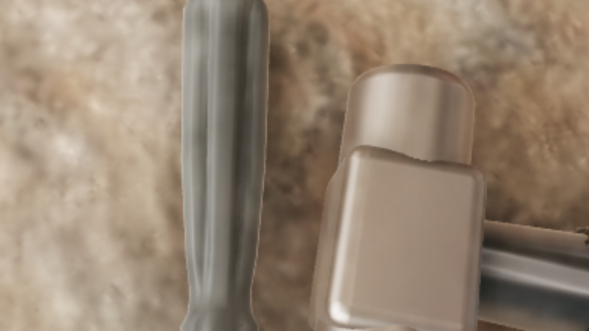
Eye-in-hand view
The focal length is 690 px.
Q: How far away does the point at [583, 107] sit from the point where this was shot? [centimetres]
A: 18.6 cm
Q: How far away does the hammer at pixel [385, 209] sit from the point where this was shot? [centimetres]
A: 13.8 cm
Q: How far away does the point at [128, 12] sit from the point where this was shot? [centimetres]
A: 17.9 cm
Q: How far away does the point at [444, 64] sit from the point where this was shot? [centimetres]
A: 18.5 cm
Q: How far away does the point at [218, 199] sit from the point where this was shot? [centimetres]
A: 14.5 cm
